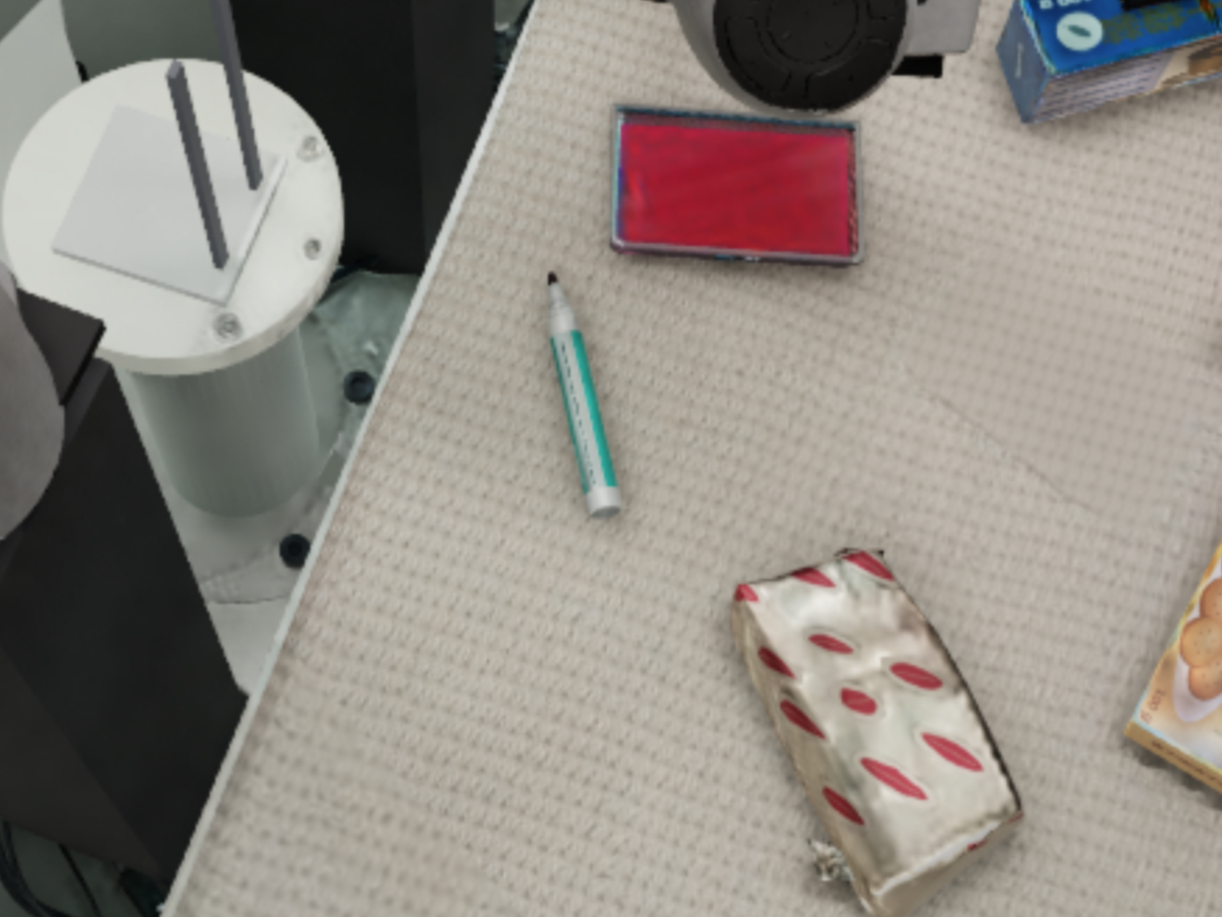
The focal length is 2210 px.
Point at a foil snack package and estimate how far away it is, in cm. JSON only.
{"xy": [929, 817], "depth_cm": 96.7}
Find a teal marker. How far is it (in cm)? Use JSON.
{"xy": [597, 465], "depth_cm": 104.1}
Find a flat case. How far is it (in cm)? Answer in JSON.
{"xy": [658, 166], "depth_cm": 110.0}
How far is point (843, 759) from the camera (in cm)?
97.7
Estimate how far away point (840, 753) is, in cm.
97.8
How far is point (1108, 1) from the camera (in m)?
1.106
